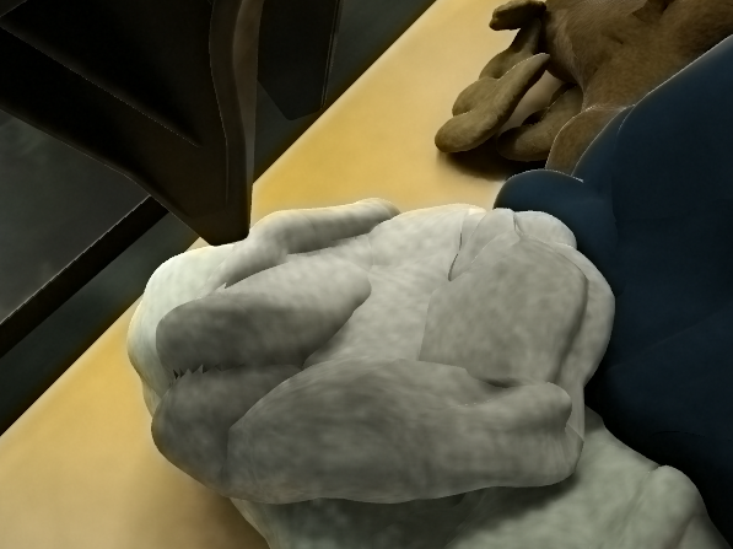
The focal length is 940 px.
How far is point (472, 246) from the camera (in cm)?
27.2
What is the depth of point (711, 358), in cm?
23.3
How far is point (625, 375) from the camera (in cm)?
23.7
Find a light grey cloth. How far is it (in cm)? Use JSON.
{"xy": [280, 408], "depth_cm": 23.6}
